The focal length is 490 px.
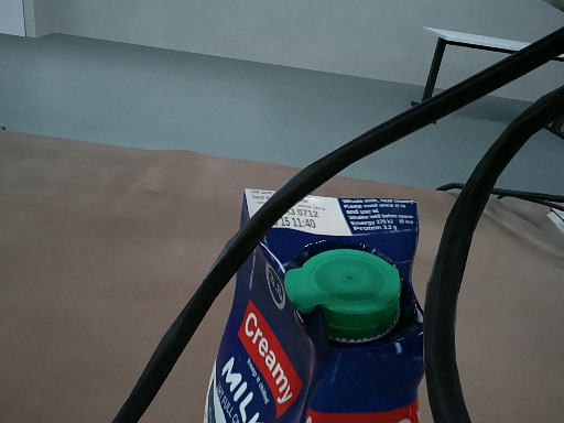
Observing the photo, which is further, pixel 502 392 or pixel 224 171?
pixel 224 171

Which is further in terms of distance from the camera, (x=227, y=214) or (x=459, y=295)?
(x=227, y=214)

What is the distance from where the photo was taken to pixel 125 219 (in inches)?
21.96

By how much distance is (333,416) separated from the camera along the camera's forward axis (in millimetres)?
138

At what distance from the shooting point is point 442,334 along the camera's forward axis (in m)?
0.072

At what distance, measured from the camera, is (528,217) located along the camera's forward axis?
2.408ft

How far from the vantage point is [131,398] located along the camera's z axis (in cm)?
12.5

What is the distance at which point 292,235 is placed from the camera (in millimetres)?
169

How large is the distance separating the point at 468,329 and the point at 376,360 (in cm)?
36.7

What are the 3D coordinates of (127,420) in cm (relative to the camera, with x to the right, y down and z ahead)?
(-3.9, 5.3, 12.4)

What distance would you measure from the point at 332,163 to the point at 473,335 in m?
0.404

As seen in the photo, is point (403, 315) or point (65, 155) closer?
point (403, 315)

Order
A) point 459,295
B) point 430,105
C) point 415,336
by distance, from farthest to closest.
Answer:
point 459,295
point 415,336
point 430,105

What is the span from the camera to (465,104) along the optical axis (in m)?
0.102

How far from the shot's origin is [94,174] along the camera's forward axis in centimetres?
65.3

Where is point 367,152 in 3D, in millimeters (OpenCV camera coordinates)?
(19, -13, 109)

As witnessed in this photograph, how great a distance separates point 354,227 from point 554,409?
321 millimetres

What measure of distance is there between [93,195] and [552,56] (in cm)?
57.7

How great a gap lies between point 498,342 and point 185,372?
28.6 centimetres

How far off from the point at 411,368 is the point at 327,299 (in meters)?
0.030

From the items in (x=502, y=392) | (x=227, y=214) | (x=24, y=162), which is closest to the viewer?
(x=502, y=392)

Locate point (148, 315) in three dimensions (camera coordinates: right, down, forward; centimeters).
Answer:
(-11.4, 8.9, 41.8)

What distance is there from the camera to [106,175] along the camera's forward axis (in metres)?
0.656
